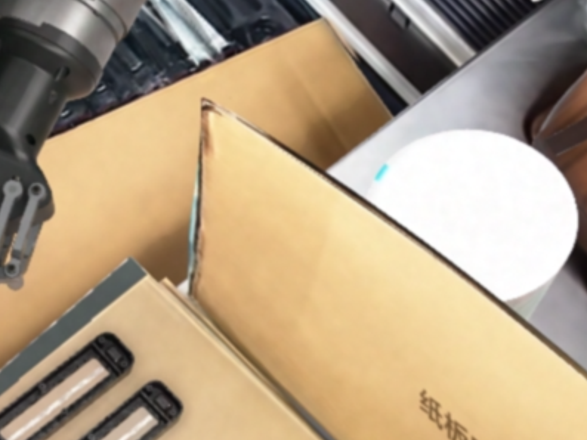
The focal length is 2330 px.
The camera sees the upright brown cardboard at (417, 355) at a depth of 1.38 metres.
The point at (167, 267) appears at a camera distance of 2.03 metres.
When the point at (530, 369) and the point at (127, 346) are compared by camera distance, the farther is the point at (127, 346).
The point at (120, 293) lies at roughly 1.58 metres from the camera.
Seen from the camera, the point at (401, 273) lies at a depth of 1.31 metres.
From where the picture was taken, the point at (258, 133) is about 1.30 metres away.
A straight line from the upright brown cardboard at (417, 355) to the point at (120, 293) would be 0.28 metres long.
